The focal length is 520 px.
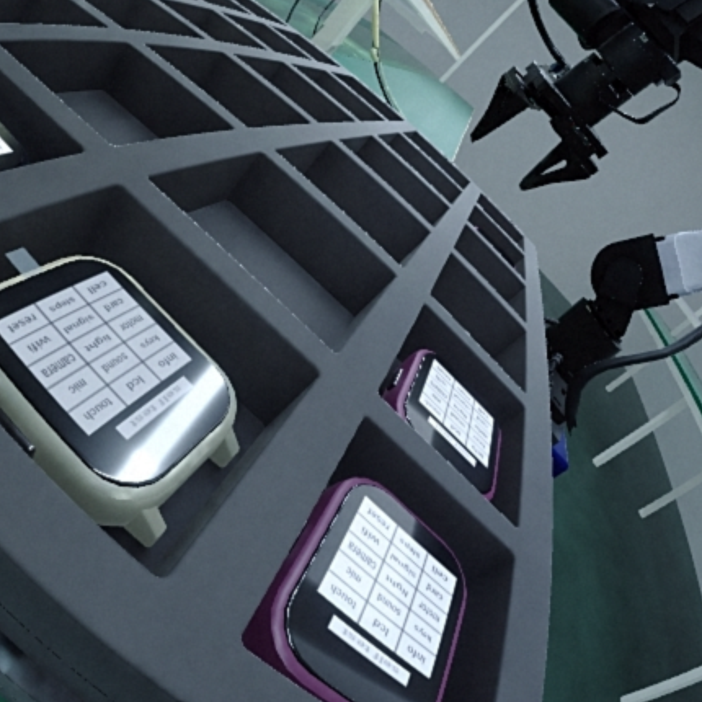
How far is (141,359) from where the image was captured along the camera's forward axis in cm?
8.6

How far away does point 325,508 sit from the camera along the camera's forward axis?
94 mm

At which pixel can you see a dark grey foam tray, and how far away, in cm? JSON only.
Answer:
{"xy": [36, 688], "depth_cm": 6.3}

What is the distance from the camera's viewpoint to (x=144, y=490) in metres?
0.072

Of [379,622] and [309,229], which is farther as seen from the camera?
[309,229]

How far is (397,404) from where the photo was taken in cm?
13.3

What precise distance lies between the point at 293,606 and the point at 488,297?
0.182m

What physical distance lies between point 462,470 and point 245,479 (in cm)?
7.3

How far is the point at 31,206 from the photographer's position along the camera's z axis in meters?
0.080

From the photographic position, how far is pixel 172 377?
8.8 centimetres

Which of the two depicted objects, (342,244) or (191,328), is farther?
(342,244)

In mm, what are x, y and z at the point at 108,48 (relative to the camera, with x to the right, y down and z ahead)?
(-84, -109, 149)

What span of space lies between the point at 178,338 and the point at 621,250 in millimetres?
418

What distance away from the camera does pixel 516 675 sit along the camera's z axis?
0.279 ft

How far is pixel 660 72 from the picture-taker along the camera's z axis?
14.48 inches

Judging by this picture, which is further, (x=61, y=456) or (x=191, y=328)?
(x=191, y=328)

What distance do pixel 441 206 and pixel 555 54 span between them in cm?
35.5

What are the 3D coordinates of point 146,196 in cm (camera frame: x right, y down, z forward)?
(-4.4, -3.4, 10.4)
